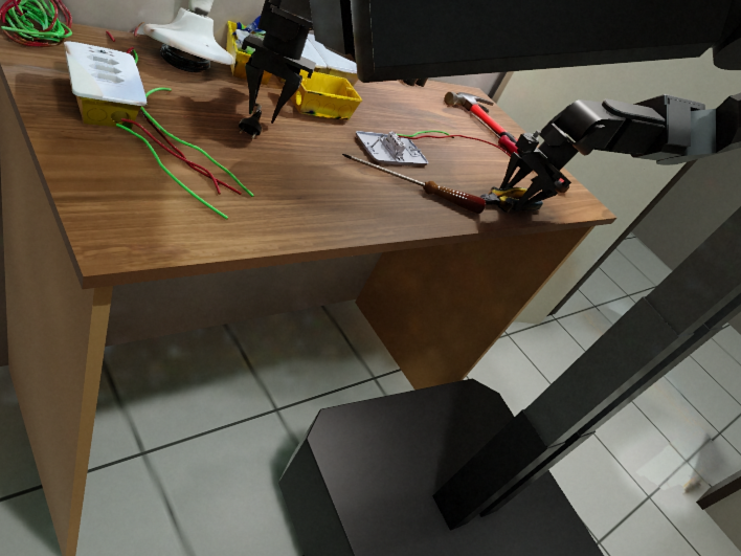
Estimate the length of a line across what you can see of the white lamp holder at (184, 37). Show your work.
True size ≈ 8.7 cm
Opposite edges: (163, 58), (212, 31)
Size in the image = √((212 - 163)² + (58 - 31)²) = 56 px
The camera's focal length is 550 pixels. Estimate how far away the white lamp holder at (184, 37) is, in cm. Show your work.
Depth = focal length × true size / size in the image = 550 × 8.7 / 56 = 85.4 cm
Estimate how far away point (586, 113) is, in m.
0.915
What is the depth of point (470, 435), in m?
1.370
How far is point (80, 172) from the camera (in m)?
0.608
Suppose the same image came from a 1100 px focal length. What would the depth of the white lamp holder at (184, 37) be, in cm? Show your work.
Depth = focal length × true size / size in the image = 1100 × 8.7 / 56 = 170.9 cm
